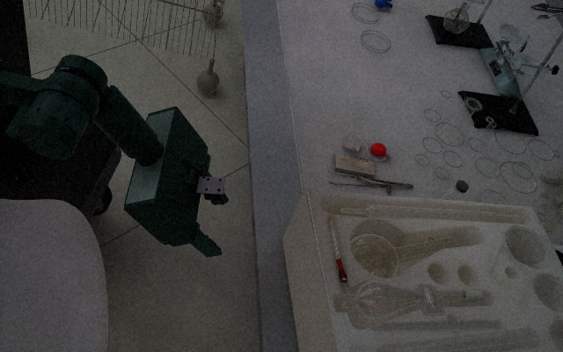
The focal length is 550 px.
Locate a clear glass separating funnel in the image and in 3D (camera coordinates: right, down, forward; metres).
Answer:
(388, 303), at (0.154, 0.183, 0.791)

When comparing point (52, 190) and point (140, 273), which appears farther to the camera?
point (140, 273)

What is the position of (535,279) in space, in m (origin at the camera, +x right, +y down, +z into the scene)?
(0.423, 0.172, 0.918)

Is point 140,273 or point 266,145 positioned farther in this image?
point 140,273

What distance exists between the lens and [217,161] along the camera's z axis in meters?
2.106

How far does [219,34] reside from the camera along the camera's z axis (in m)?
2.599

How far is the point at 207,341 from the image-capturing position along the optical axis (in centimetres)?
165.2

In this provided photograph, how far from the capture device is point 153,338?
1618 millimetres

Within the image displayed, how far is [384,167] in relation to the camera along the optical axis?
3.981 feet

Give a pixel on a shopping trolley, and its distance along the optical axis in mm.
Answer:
(209, 18), 2577 mm

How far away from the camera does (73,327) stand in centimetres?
86.0

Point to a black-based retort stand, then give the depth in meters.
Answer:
(469,40), 1.627 meters

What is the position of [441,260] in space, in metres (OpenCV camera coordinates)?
(0.257, 0.137, 0.885)

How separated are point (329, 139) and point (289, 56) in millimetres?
278

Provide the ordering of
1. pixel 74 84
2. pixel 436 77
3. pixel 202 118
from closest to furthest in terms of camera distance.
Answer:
pixel 74 84
pixel 436 77
pixel 202 118

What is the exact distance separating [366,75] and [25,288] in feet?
3.050

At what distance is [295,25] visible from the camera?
4.817 ft

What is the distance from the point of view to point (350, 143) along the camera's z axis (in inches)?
48.04

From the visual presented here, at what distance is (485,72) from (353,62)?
412mm

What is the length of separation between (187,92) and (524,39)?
131.5 centimetres
